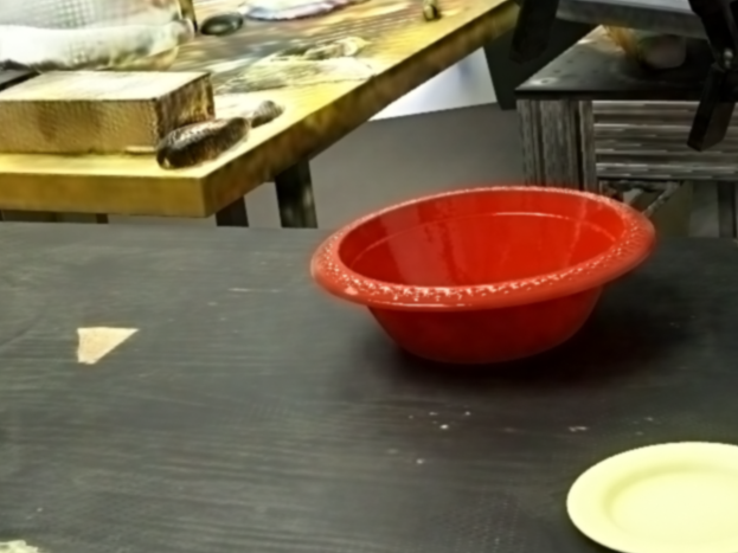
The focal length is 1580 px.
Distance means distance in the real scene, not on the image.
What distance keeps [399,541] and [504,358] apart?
0.172m

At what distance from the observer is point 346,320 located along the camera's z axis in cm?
87.4

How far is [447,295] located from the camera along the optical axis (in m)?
0.744

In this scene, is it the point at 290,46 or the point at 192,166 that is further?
the point at 290,46

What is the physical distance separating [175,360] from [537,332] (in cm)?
20.1

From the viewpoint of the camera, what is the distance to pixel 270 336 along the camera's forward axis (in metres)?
0.864

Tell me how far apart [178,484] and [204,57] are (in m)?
0.835

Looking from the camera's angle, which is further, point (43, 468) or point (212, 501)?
point (43, 468)

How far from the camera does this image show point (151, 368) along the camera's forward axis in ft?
2.760

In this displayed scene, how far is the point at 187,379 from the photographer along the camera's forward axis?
2.695 feet

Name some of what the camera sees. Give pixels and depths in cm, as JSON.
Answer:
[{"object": "red bowl", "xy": [486, 255], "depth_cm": 88.4}, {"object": "yellow plate", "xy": [621, 503], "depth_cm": 63.9}, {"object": "small tan box", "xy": [12, 128], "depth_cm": 120.9}]

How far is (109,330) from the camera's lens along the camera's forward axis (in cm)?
90.2

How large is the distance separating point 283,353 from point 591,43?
1.237ft

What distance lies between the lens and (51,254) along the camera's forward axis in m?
1.052

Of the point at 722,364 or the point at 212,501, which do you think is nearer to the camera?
the point at 212,501

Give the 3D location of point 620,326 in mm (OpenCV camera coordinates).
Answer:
(130, 26, 819)

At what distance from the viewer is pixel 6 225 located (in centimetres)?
112.8

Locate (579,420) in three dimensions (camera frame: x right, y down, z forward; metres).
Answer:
(0.096, 0.066, 0.720)
